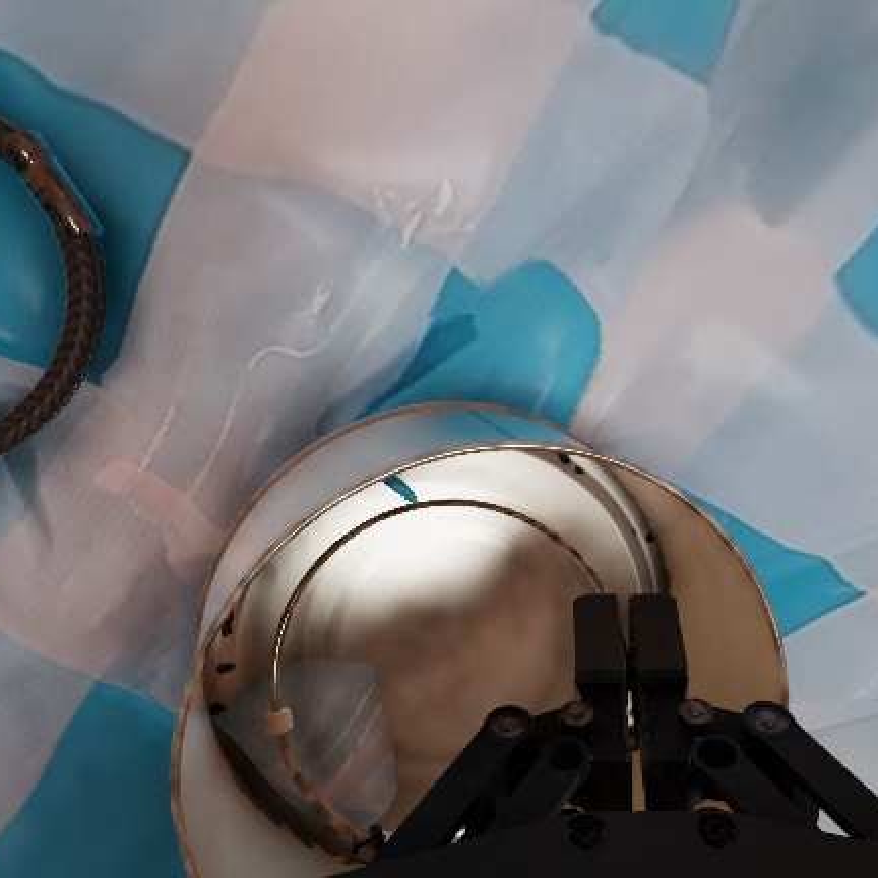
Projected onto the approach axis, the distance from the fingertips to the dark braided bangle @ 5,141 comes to 48 mm.
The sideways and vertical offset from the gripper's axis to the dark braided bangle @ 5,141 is 114 mm left and 73 mm up.
